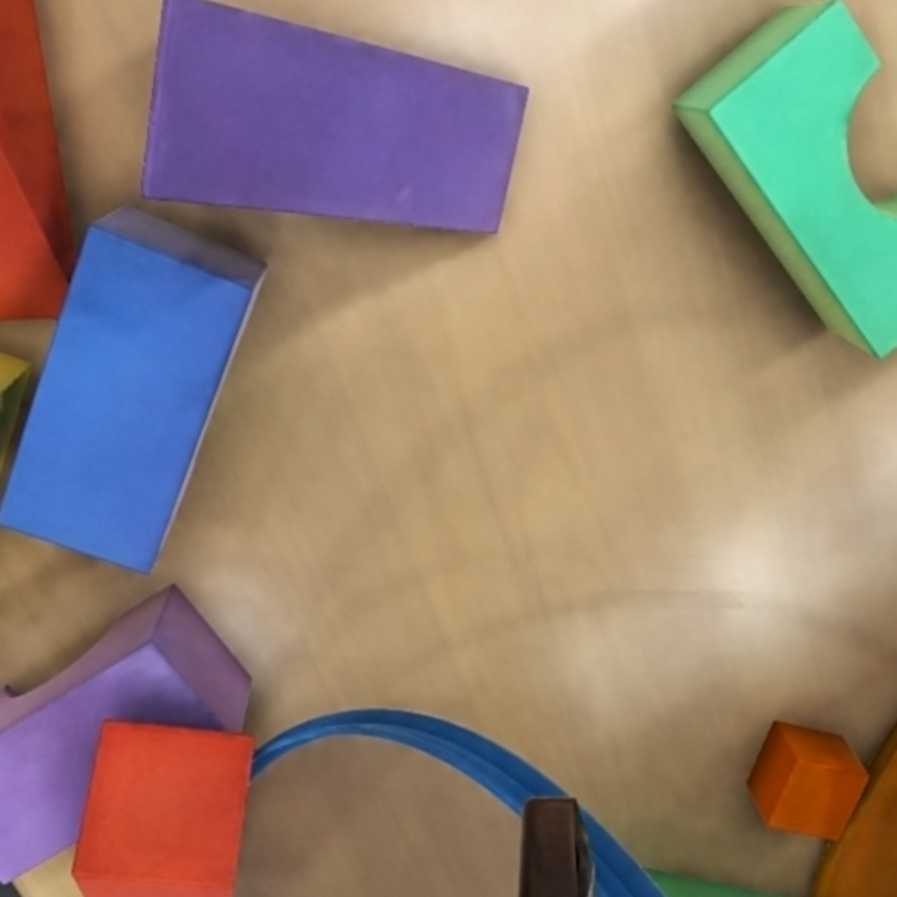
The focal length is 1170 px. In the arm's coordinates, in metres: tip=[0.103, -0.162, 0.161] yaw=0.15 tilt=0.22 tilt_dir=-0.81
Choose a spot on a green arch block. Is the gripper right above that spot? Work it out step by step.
Green arch block: at (750, 116)
Going straight down, the gripper lands at: (565, 457)
Gap right in the image: about 0.031 m
Gap up in the image: about 0.092 m
Image right, in the arm's axes = (cos(yaw), sin(yaw)) = (cos(0.15), sin(0.15)) = (0.989, 0.149)
Image up, in the arm's axes = (-sin(yaw), cos(yaw)) = (-0.149, 0.989)
Move = gap right * image right + gap up * image up = 0.031 * (0.989, 0.149) + 0.092 * (-0.149, 0.989) = (0.017, 0.096) m
New position = tip + move = (0.103, -0.162) + (0.017, 0.096) = (0.120, -0.066) m
Length of the move = sqrt(0.017^2 + 0.096^2) = 0.097 m
Lined up (within 0.02 m)? 0.097 >= 0.02, so no
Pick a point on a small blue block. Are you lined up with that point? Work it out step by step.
Small blue block: at (178, 286)
Going straight down, the gripper lands at: (565, 457)
Gap right in the image: about -0.095 m
Gap up in the image: about 0.053 m
Image right, in the arm's axes = (cos(yaw), sin(yaw)) = (cos(0.15), sin(0.15)) = (0.989, 0.149)
Image up, in the arm's axes = (-sin(yaw), cos(yaw)) = (-0.149, 0.989)
Move = gap right * image right + gap up * image up = -0.095 * (0.989, 0.149) + 0.053 * (-0.149, 0.989) = (-0.102, 0.038) m
New position = tip + move = (0.103, -0.162) + (-0.102, 0.038) = (0.001, -0.124) m
Length of the move = sqrt((-0.102)^2 + 0.038^2) = 0.109 m
Lined up (within 0.02 m)? 0.109 >= 0.02, so no
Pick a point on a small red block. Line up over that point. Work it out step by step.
Small red block: at (160, 870)
Going straight down, the gripper lands at: (565, 457)
Gap right in the image: about -0.103 m
Gap up in the image: about -0.075 m
Image right, in the arm's axes = (cos(yaw), sin(yaw)) = (cos(0.15), sin(0.15)) = (0.989, 0.149)
Image up, in the arm's axes = (-sin(yaw), cos(yaw)) = (-0.149, 0.989)
Move = gap right * image right + gap up * image up = -0.103 * (0.989, 0.149) + (-0.075) * (-0.149, 0.989) = (-0.091, -0.090) m
New position = tip + move = (0.103, -0.162) + (-0.091, -0.090) = (0.012, -0.252) m
Length of the move = sqrt((-0.091)^2 + (-0.090)^2) = 0.128 m
Lined up before moving (within 0.02 m)? 0.128 >= 0.02, so no
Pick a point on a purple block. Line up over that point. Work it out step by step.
Purple block: at (440, 139)
Going straight down, the gripper lands at: (565, 457)
Gap right in the image: about -0.037 m
Gap up in the image: about 0.084 m
Image right, in the arm's axes = (cos(yaw), sin(yaw)) = (cos(0.15), sin(0.15)) = (0.989, 0.149)
Image up, in the arm's axes = (-sin(yaw), cos(yaw)) = (-0.149, 0.989)
Move = gap right * image right + gap up * image up = -0.037 * (0.989, 0.149) + 0.084 * (-0.149, 0.989) = (-0.049, 0.078) m
New position = tip + move = (0.103, -0.162) + (-0.049, 0.078) = (0.054, -0.084) m
Length of the move = sqrt((-0.049)^2 + 0.078^2) = 0.092 m
Lined up before moving (within 0.02 m)? 0.092 >= 0.02, so no
